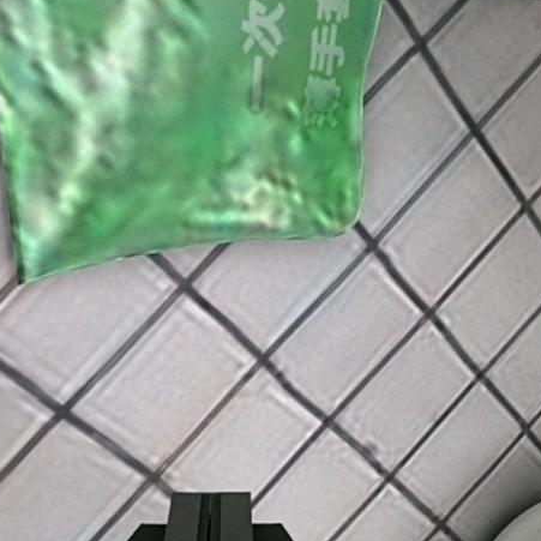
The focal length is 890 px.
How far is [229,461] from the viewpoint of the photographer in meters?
0.274

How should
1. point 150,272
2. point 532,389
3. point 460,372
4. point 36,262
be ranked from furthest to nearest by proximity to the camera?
point 532,389, point 460,372, point 150,272, point 36,262

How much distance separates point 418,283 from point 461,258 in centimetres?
1.7

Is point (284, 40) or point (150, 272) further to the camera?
point (150, 272)

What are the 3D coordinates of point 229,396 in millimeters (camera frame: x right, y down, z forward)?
(-12, 37, 265)

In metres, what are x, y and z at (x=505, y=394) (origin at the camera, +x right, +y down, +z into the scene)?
(0.084, 0.044, 0.322)

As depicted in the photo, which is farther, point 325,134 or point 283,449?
point 283,449

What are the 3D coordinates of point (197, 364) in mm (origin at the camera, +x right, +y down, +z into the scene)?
(-21, 27, 256)

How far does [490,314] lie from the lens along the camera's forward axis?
303 mm

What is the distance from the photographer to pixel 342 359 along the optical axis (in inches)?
11.03

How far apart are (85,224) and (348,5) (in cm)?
8.6

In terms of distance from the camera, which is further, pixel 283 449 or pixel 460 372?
pixel 460 372

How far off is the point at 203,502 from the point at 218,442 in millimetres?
123

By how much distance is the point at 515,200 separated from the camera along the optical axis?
29.0 centimetres

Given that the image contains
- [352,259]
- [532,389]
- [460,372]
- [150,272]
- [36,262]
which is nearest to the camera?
[36,262]

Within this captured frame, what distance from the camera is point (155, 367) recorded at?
24.9 centimetres

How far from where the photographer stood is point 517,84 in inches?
10.72

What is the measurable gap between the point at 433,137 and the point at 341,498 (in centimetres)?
12.5

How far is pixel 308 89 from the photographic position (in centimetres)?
22.4

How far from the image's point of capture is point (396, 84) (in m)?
0.252

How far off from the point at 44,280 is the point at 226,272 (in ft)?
0.168

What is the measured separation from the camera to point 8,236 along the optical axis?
216 millimetres
